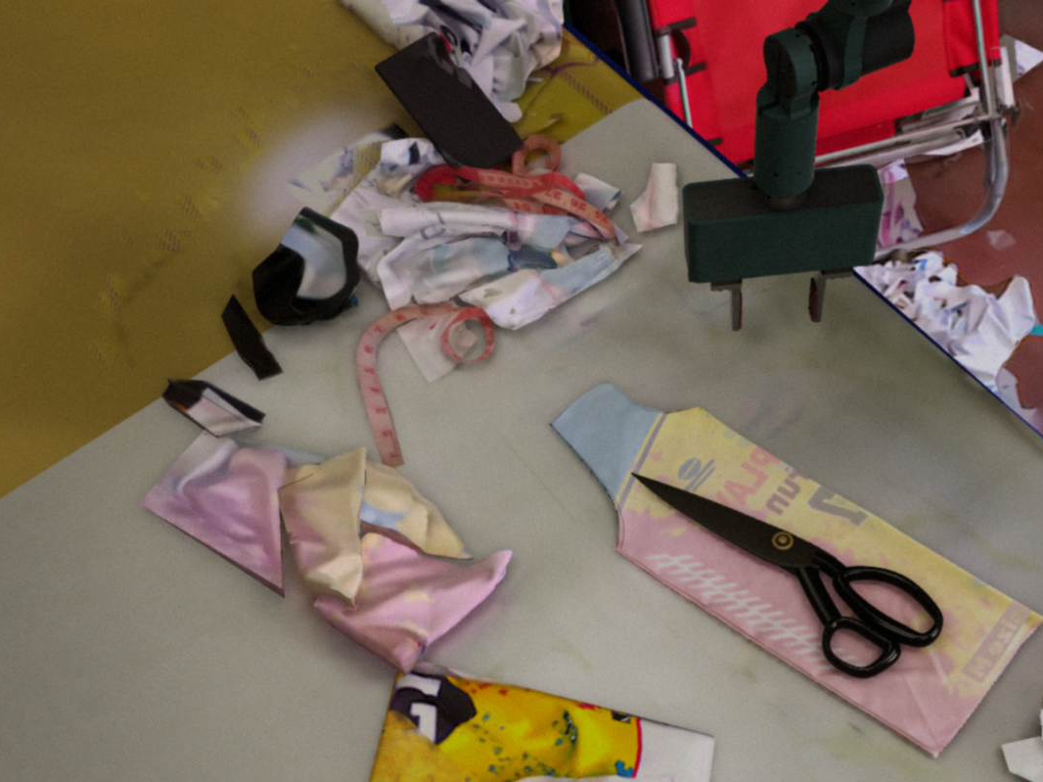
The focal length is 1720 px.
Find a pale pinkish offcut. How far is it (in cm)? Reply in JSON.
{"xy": [660, 208], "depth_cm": 163.2}
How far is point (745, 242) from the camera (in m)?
1.374
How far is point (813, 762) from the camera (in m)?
1.303
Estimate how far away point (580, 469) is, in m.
1.482
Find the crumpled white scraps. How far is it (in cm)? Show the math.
Position in the image: (411, 162)
Edge pixels: (406, 190), (414, 138)
Apparent size = sqrt((414 - 406)^2 + (190 - 138)^2) = 53 px
Actual size ≈ 5.1 cm
Distance = focal length * actual size / apparent size = 1720 * 5.1 / 53 = 165.5 cm
